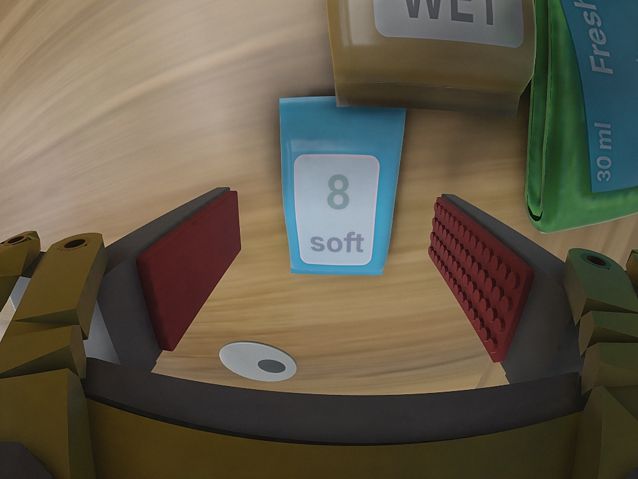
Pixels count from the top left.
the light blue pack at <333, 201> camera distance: 12.8 centimetres
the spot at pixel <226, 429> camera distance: 2.0 centimetres
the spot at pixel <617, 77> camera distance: 6.8 centimetres
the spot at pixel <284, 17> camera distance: 9.9 centimetres
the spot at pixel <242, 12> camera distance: 9.8 centimetres
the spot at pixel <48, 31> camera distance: 9.2 centimetres
